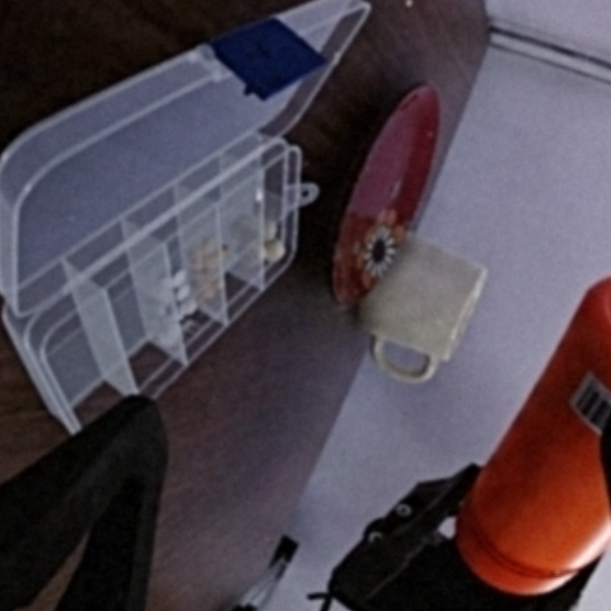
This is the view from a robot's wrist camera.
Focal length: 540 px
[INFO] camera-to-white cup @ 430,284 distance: 0.433 meters.
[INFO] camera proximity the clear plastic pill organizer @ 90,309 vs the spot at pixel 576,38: The clear plastic pill organizer @ 90,309.
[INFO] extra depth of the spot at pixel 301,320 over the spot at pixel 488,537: 0.202 meters.
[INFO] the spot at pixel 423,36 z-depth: 0.324 meters.
